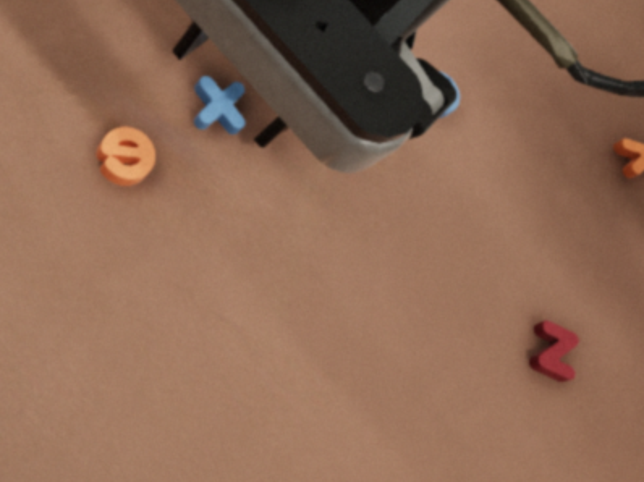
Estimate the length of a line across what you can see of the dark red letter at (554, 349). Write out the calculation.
Real size ~ 2.7 cm
Edges: (551, 378), (558, 325)
Apparent size = sqrt((558 - 551)**2 + (378 - 325)**2) = 53 px
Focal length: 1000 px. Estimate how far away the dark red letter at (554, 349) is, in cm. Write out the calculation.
Distance = focal length * real size / apparent size = 1000 * 2.7 / 53 = 50.9 cm
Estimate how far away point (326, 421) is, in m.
0.441
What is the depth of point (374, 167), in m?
0.510
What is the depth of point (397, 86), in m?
0.290
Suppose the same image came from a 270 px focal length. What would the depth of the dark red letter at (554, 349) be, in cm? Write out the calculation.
Distance = focal length * real size / apparent size = 270 * 2.7 / 53 = 13.8 cm
